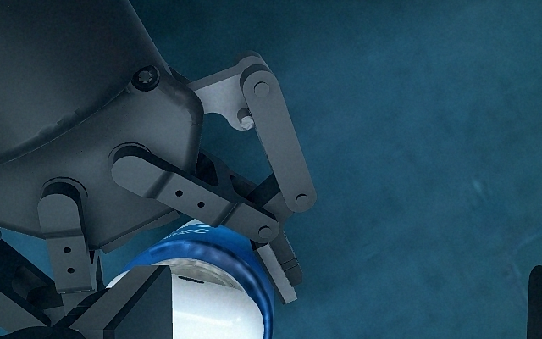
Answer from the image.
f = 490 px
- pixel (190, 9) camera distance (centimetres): 28
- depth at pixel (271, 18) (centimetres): 28
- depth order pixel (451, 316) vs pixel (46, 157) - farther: pixel (451, 316)
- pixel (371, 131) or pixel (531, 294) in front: pixel (531, 294)
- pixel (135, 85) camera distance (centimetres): 15
